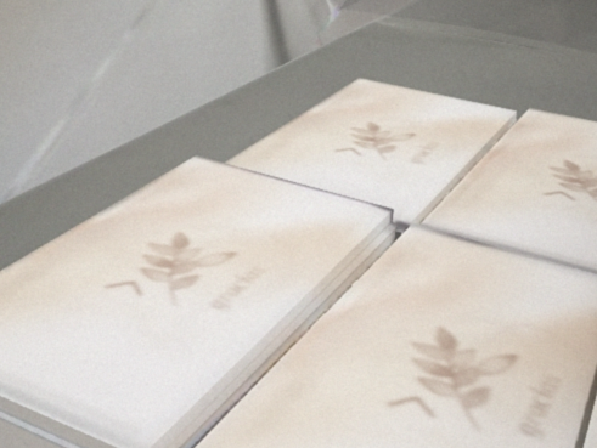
Question: Range to the point at (101,327)? In centimetres, please. Number only.
Answer: 14.7

Question: Let me know the depth of the point at (96,262). In centimetres, please. Number only.
Answer: 16.5

Question: camera to the point at (578,401) distance pls
In centimetres, please. Number only.
Answer: 13.6

Question: What is the distance between the camera and the point at (268,197)? In centimetres, please. Number only.
Answer: 19.3

Question: Nearer to camera: the point at (231,367), or the point at (146,244)?
Answer: point at (231,367)

